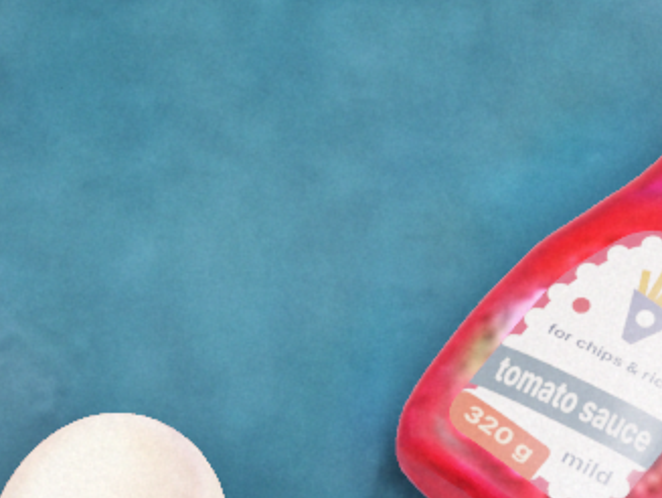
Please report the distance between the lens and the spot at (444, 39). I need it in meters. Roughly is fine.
Along the camera's viewing axis, the spot at (444, 39) is 1.6 m out.

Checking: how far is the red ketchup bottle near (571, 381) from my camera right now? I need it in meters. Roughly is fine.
The camera sees the red ketchup bottle near (571, 381) at a depth of 1.5 m.

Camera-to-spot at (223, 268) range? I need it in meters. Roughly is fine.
The z-distance from the camera to the spot at (223, 268) is 1.6 m.

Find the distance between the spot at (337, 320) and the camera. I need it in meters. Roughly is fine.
Seen from the camera, the spot at (337, 320) lies at a depth of 1.6 m.

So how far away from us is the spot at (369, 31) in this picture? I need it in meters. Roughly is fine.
The spot at (369, 31) has a depth from the camera of 1.6 m.

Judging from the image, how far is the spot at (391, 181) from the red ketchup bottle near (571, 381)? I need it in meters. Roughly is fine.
The distance separating the spot at (391, 181) and the red ketchup bottle near (571, 381) is roughly 0.1 m.

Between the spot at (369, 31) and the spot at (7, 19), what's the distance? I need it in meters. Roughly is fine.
The segment joining the spot at (369, 31) and the spot at (7, 19) has a length of 0.1 m.

